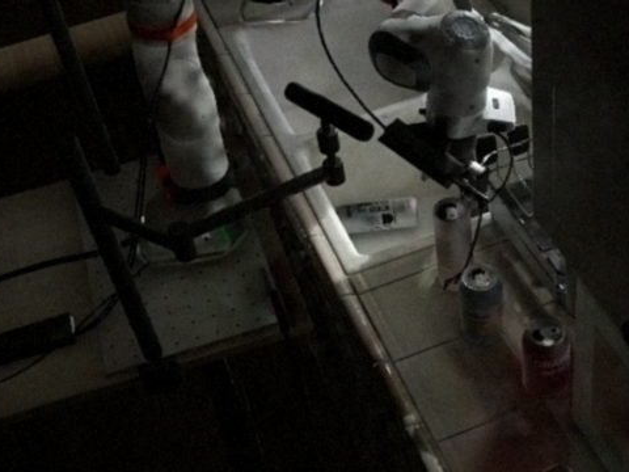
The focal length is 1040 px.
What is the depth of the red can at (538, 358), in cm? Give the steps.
Actual size ≈ 6.7 cm
Endpoints: (521, 358), (570, 358)
Apparent size = 570 − 521 = 49 px
Distance = focal length × actual size / apparent size = 1040 × 6.7 / 49 = 142.2 cm
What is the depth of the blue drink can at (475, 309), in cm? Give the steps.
Actual size ≈ 6.6 cm
Endpoints: (459, 311), (504, 308)
Apparent size = √((504 − 459)² + (311 − 308)²) = 45 px
Distance = focal length × actual size / apparent size = 1040 × 6.6 / 45 = 152.5 cm
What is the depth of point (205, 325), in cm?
190.4
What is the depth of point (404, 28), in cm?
143.8
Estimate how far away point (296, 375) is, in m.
1.892
